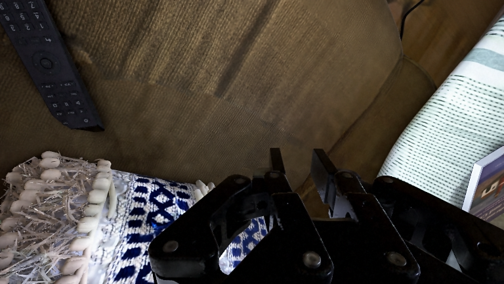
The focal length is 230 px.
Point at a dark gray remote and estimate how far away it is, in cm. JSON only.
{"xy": [40, 58], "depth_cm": 25.4}
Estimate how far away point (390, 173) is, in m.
0.471
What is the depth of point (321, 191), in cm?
14.3
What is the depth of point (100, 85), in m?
0.296
